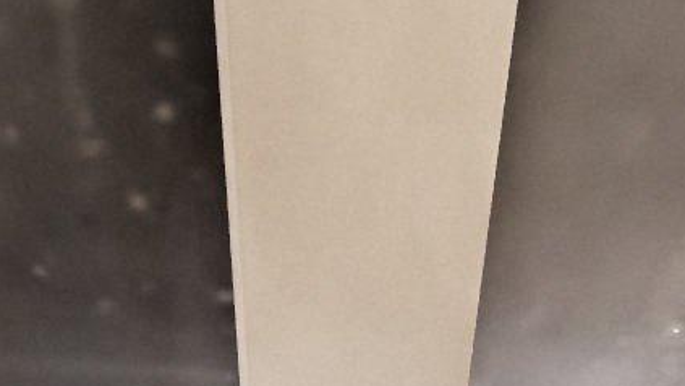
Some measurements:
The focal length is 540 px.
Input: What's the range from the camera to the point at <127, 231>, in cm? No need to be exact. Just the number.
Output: 10
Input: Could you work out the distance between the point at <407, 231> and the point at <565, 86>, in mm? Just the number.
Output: 37
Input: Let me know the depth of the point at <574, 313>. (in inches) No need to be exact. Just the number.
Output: 4
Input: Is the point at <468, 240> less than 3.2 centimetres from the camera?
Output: nope
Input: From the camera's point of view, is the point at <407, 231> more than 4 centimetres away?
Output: yep
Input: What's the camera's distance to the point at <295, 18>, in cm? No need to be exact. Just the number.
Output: 7
